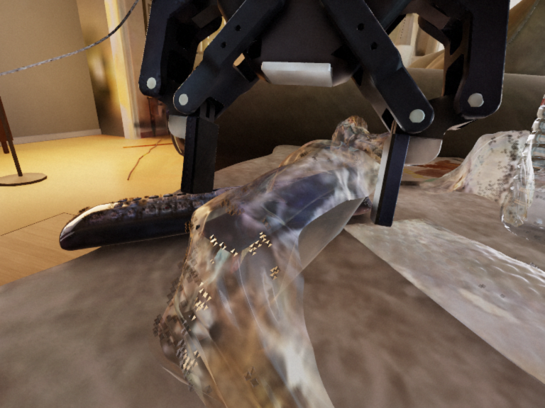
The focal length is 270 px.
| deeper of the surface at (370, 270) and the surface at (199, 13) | the surface at (370, 270) |
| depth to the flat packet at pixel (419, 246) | 0.165 metres |
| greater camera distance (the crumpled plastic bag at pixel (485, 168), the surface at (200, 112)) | the crumpled plastic bag at pixel (485, 168) |
